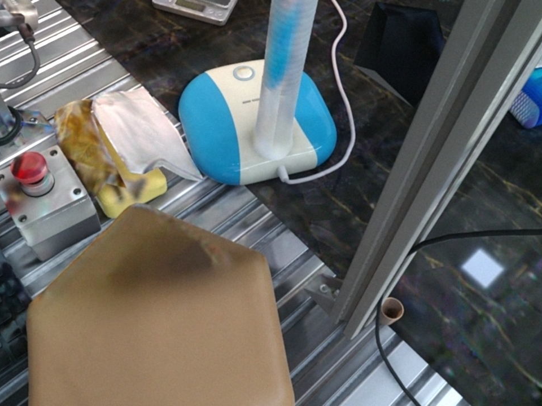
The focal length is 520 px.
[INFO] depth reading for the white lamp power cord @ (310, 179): 22.0 inches
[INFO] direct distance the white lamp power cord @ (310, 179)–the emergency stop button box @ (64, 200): 9.8 inches
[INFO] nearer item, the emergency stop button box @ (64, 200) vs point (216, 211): the emergency stop button box @ (64, 200)
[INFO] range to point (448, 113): 10.4 inches
